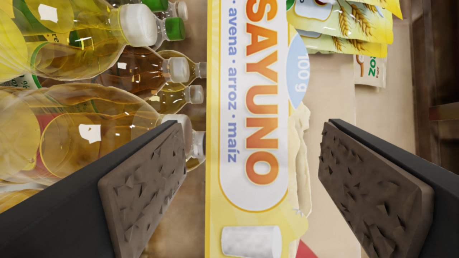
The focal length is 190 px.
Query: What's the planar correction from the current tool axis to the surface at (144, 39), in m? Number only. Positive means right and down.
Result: (-0.080, -0.054)
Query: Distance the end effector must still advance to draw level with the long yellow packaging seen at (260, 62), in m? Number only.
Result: 0.026
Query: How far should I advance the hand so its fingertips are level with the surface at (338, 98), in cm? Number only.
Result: 16.4
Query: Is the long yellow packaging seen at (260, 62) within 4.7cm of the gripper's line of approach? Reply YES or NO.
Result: YES
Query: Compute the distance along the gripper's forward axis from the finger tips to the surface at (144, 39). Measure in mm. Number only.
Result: 78
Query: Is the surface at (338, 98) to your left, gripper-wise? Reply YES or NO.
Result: NO
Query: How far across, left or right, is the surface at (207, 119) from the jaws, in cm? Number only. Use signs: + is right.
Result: -2.1
